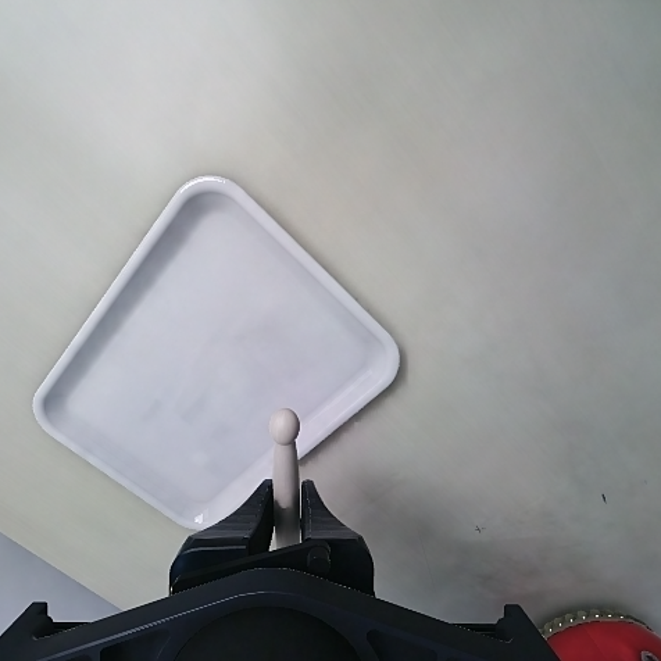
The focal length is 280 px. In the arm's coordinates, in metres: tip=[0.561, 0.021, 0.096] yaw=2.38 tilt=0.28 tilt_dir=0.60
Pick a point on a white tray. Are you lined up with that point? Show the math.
White tray: pixel (264, 328)
Where the gripper would land: (298, 424)
Gap right in the image ≈ -0.024 m
Gap up in the image ≈ 0.085 m
Image right, in the arm's axes = (cos(yaw), sin(yaw)) = (cos(2.38), sin(2.38)) = (-0.724, 0.690)
Image up, in the arm's axes = (-sin(yaw), cos(yaw)) = (-0.690, -0.724)
Move = gap right · image right + gap up · image up = -0.024 · (-0.724, 0.690) + 0.085 · (-0.690, -0.724) = (-0.041, -0.078) m
New position = tip + move = (0.561, 0.021) + (-0.041, -0.078) = (0.520, -0.057) m
Length of the move = √((-0.041)² + (-0.078)²) = 0.088 m
Lined up (within 0.02 m)? 0.088 ≥ 0.02, so no
